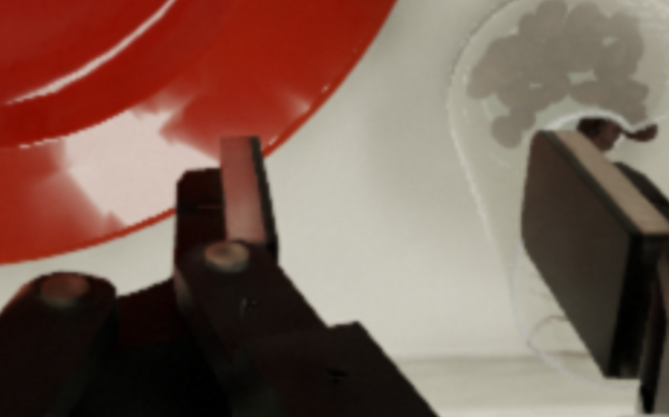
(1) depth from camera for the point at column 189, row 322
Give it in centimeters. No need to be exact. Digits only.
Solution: 12
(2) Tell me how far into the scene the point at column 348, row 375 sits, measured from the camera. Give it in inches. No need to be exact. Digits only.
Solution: 4
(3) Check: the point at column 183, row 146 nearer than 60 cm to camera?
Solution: yep
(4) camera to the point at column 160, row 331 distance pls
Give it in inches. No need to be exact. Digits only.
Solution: 5
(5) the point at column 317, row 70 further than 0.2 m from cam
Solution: yep
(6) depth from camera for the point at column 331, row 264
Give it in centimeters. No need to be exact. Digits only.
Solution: 34
